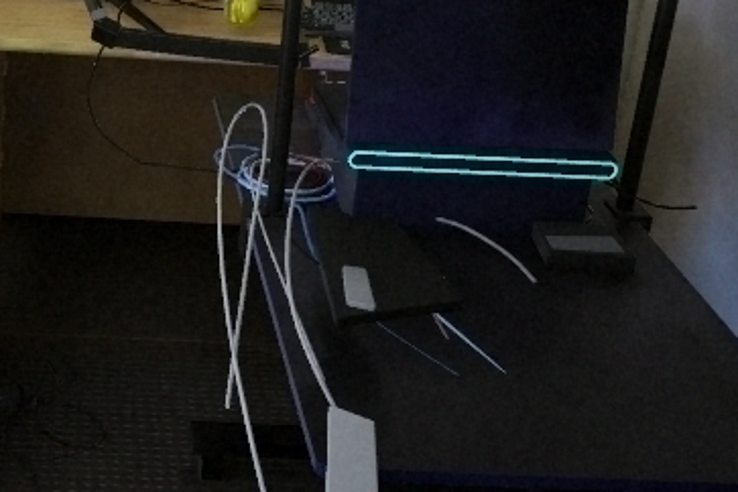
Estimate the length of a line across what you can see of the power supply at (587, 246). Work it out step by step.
True size: about 13.2 cm
Opposite edges: (534, 242), (631, 251)
Size in pixels = sqrt((631 - 534)^2 + (251 - 242)^2) = 97 px
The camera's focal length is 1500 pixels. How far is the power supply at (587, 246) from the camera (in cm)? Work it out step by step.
Distance from the camera = focal length * true size / size in pixels = 1500 * 13.2 / 97 = 204.1 cm
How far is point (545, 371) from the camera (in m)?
1.808
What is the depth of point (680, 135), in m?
3.315
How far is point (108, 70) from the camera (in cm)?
359.2
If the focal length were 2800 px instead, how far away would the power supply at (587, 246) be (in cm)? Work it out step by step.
Distance from the camera = focal length * true size / size in pixels = 2800 * 13.2 / 97 = 381.0 cm
